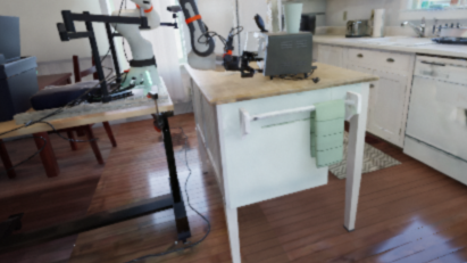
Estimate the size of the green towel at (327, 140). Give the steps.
Real size ≈ 29.8 cm
Edge pixels: (327, 101), (327, 166)
Apparent size = 166 - 101 = 65 px
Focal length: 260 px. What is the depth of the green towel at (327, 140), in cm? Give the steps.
Distance = focal length × real size / apparent size = 260 × 29.8 / 65 = 119.2 cm
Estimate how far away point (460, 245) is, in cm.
136.2
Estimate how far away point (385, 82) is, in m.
2.244
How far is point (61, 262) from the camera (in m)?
1.425
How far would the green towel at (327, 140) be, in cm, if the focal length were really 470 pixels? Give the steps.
Distance = focal length × real size / apparent size = 470 × 29.8 / 65 = 215.5 cm
